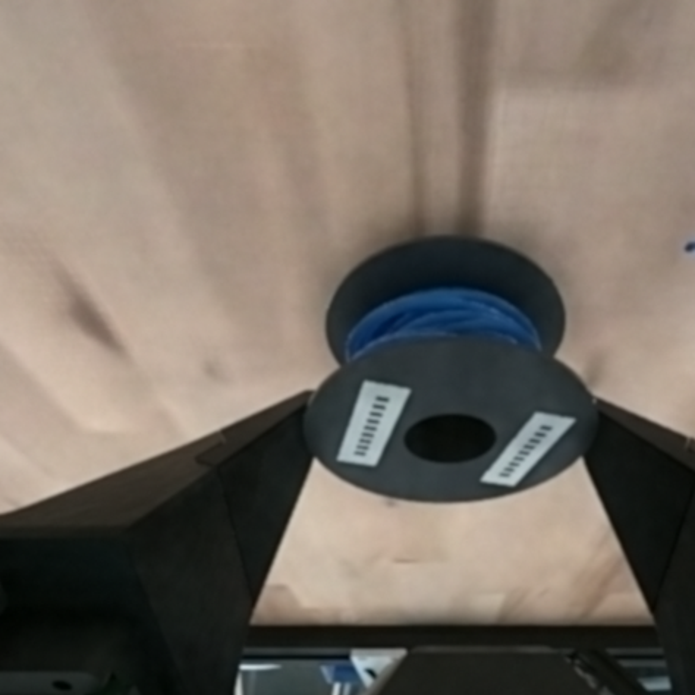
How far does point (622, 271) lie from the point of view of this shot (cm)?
Depth: 13.5 cm.
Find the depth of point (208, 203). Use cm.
Around 13.9 cm.
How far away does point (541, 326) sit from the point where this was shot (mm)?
Around 129 mm.
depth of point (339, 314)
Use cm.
13.5 cm or so.
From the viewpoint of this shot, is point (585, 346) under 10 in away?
Yes.
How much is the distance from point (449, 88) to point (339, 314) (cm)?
Close to 6.5 cm.
